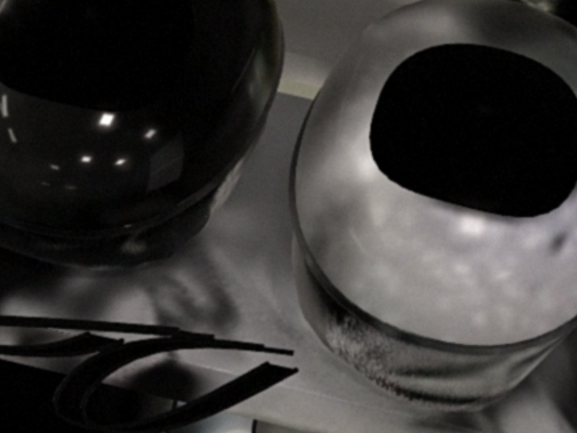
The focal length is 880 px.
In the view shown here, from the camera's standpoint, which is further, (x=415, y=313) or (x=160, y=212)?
(x=160, y=212)

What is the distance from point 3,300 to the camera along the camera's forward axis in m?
0.773

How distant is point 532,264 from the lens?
0.671m

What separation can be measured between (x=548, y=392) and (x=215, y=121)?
0.392 m

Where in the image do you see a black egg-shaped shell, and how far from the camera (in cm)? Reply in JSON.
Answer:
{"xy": [92, 96], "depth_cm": 74.7}

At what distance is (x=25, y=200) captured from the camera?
746 mm

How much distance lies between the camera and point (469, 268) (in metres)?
0.666

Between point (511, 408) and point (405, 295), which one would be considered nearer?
point (405, 295)

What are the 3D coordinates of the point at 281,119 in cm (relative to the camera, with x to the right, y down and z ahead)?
(-0.9, -12.9, 116.3)

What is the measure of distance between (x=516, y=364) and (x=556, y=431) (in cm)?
9.3

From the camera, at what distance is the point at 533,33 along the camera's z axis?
81.3cm

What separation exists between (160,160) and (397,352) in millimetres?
260

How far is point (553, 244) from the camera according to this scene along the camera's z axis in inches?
26.75

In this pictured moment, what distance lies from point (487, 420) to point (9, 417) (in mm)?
506

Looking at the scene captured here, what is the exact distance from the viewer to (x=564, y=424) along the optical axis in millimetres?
770

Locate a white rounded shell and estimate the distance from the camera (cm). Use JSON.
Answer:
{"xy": [503, 119], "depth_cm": 71.6}

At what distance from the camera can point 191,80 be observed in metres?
0.789

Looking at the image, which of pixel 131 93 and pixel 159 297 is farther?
pixel 159 297

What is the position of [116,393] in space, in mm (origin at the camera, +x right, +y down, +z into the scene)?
(-196, 202, 995)
